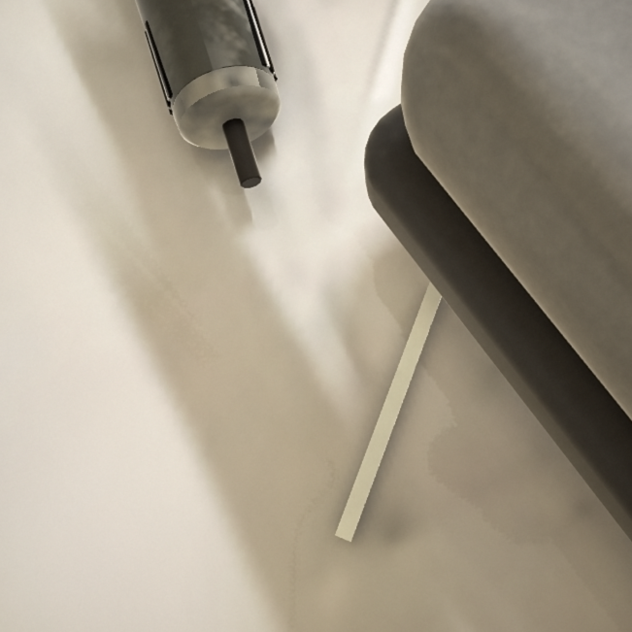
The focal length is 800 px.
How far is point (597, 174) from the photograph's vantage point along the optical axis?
227 mm

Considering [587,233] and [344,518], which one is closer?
[587,233]

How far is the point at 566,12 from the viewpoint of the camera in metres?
0.236

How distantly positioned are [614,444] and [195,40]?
27.4 cm

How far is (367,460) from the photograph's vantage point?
39.0 cm

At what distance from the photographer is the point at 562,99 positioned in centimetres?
23.2

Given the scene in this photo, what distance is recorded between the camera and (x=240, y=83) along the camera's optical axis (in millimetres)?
397

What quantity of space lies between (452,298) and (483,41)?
0.121m

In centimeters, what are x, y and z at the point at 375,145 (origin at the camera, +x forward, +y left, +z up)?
(33.6, -2.5, 7.1)

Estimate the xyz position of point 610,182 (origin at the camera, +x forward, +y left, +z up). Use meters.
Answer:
(0.225, -0.083, 0.037)

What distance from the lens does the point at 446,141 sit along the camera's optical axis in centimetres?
26.0

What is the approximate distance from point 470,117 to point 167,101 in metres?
0.217

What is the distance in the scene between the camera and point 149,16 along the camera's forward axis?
0.421 m

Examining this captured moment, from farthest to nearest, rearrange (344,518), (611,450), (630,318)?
(344,518), (611,450), (630,318)

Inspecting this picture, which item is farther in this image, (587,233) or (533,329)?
(533,329)

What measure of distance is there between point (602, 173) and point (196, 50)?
0.792ft

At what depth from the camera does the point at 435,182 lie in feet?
1.048
